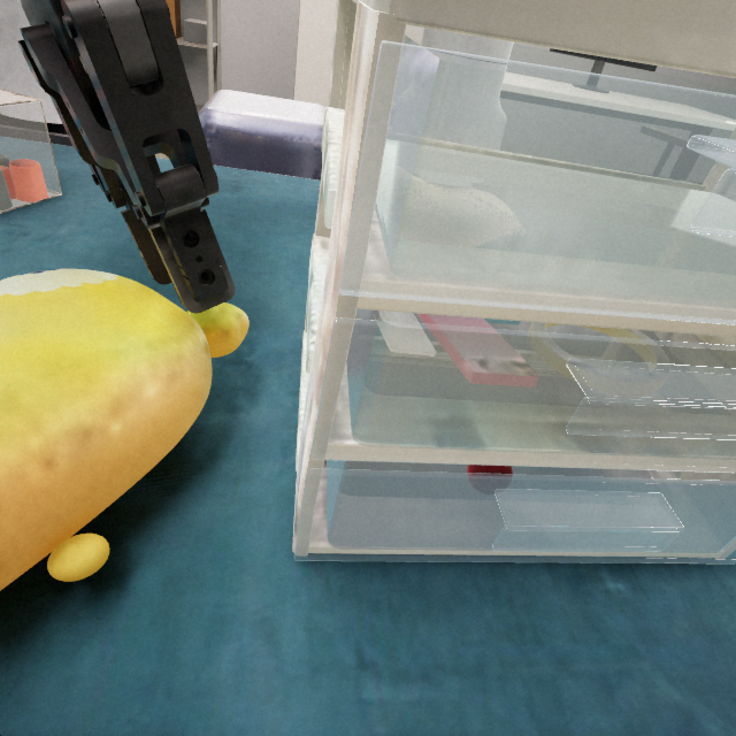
Taking depth into account, what's the distance between pixel column 139, row 483 and pixel column 301, row 263?
A: 5.3 inches B: 9.7 inches
B: 9.7 inches
Estimate the distance that separates pixel column 45, row 511 and pixel column 163, row 423.
A: 1.9 inches B: 0.9 inches
A: 1.9 inches
Which is closer to the camera if you compare pixel column 45, row 511 and pixel column 293, row 261?
A: pixel column 293, row 261 B: pixel column 45, row 511
B: pixel column 45, row 511
Guess how far pixel column 129, row 537 is from the lens.
A: 32.8 inches B: 12.5 inches C: 7.8 inches D: 20.3 inches
C: 7.8 inches
